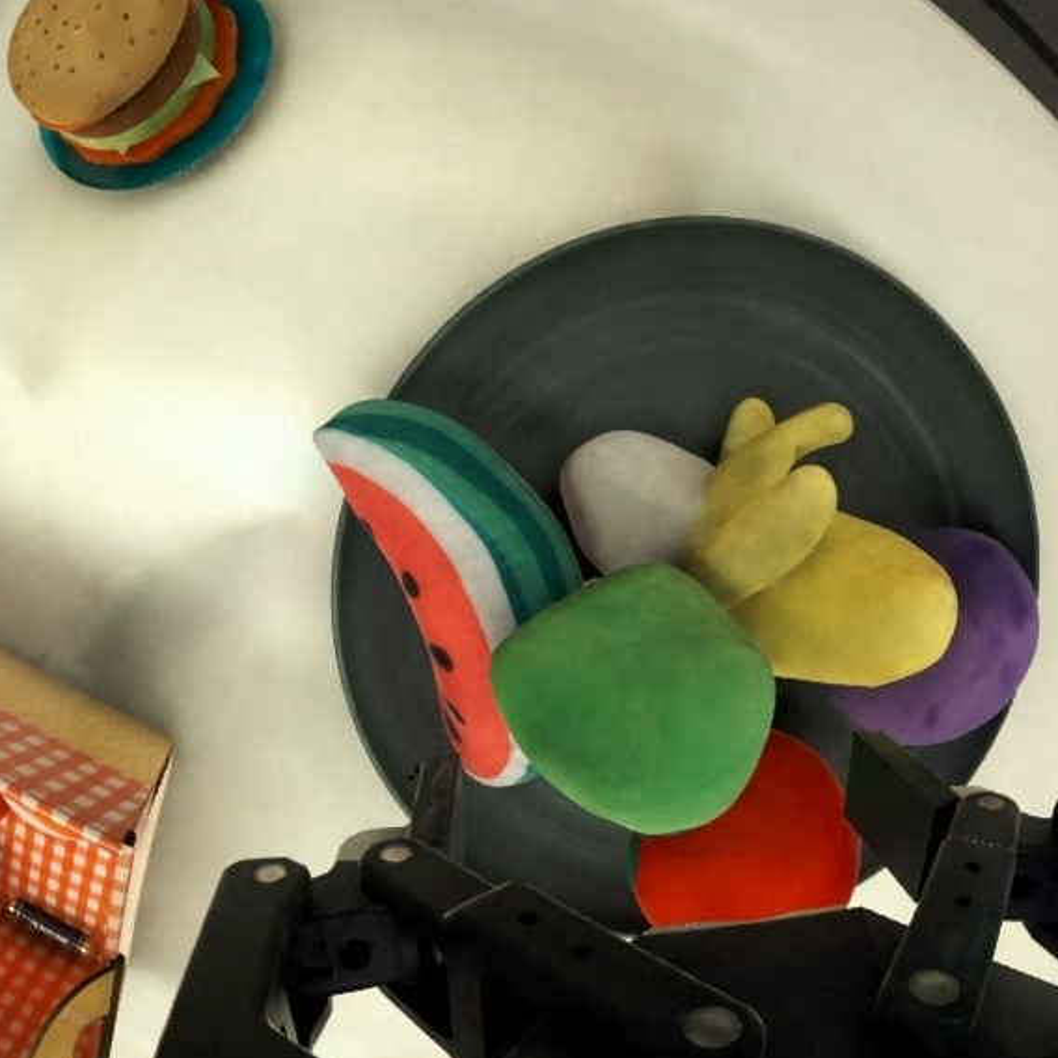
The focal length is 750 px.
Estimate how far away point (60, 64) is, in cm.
16.3
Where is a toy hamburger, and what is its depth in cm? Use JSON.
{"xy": [69, 79], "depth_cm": 16.6}
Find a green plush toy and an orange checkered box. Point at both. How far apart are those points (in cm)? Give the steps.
Green plush toy: at (647, 673), depth ≈ 15.9 cm
Orange checkered box: at (19, 1006), depth ≈ 25.8 cm
Gap in the image plane ≈ 29.4 cm
Depth gap = 25.8 - 15.9 = 9.9 cm
Total distance = sqrt(gap in the image plane^2 + depth gap^2) = sqrt(29.4^2 + 9.9^2) = 31.0 cm
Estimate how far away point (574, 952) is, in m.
0.08
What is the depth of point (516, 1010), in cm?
9.1
